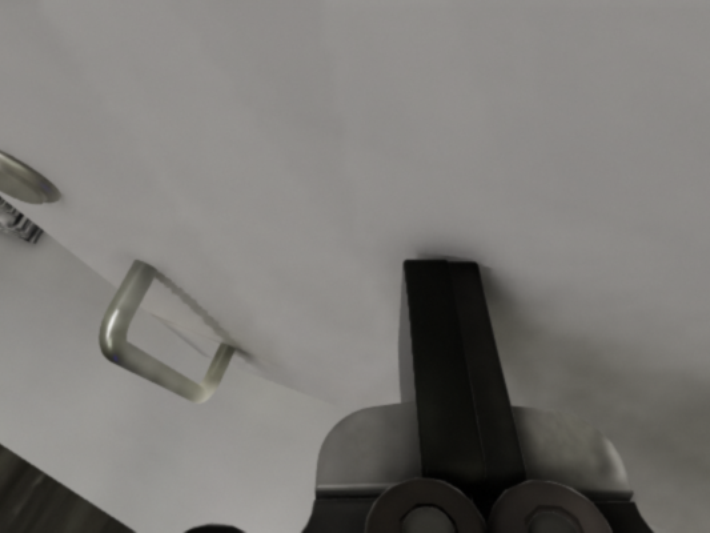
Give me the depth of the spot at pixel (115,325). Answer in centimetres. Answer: 16.5 cm
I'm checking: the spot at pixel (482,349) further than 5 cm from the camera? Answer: yes
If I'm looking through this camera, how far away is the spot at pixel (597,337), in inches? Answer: 3.8 in
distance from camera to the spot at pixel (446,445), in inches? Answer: 2.4 in
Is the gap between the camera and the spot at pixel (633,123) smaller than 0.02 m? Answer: no
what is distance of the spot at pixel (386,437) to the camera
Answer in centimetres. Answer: 6.5 cm
